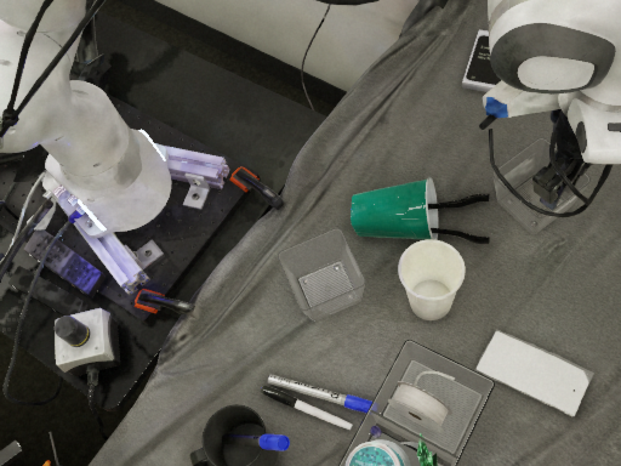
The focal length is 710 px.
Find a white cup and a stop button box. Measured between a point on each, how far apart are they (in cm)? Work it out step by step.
White cup: pixel (431, 271), depth: about 102.4 cm
Stop button box: pixel (95, 353), depth: about 101.7 cm
Offset in the image plane: about 50.0 cm
Depth offset = 102.4 - 101.7 = 0.7 cm
Straight-line distance = sqrt(offset in the image plane^2 + depth offset^2) = sqrt(50.0^2 + 0.7^2) = 50.0 cm
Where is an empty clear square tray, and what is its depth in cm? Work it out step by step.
Pixel: (300, 261)
Opposite edges: (308, 239), (339, 311)
Size in pixels = sqrt((339 - 308)^2 + (311 - 239)^2) = 78 px
Physical size: about 11.8 cm
Distance from the camera = focal length * physical size / size in pixels = 710 * 11.8 / 78 = 107.4 cm
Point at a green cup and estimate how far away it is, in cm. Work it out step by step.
Pixel: (415, 216)
Opposite edges: (350, 208), (428, 208)
Size in pixels = 428 - 350 = 78 px
Physical size: about 12.1 cm
Distance from the camera = focal length * physical size / size in pixels = 710 * 12.1 / 78 = 110.1 cm
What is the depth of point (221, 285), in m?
1.08
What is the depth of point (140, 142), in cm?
106.3
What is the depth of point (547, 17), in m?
0.65
